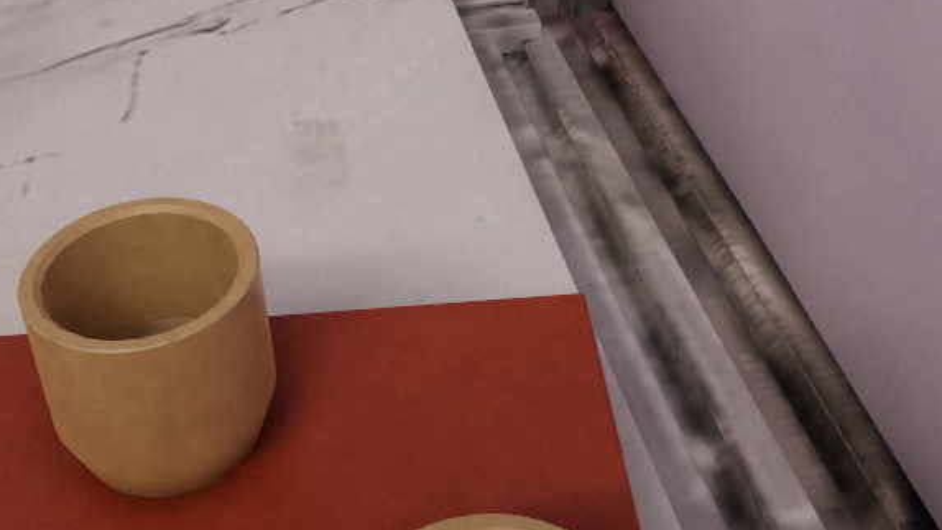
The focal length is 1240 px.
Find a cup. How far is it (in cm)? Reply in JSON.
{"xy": [188, 349], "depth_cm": 18.3}
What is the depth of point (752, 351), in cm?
32.4
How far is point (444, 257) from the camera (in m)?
0.29
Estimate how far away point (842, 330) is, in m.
0.31
